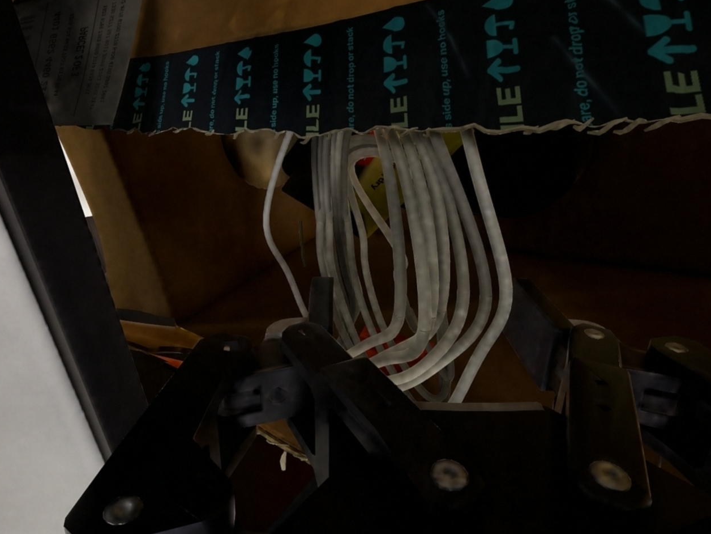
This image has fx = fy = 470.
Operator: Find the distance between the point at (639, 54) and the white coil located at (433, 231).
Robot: 5.4 centimetres
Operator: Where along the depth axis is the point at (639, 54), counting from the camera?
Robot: 9.3 centimetres
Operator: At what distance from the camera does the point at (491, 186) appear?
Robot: 29.0 centimetres
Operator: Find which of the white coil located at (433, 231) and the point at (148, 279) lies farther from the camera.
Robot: the point at (148, 279)
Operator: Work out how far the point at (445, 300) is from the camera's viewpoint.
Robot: 11.5 centimetres
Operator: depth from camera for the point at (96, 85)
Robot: 21.5 centimetres
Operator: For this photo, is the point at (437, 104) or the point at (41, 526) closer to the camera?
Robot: the point at (437, 104)
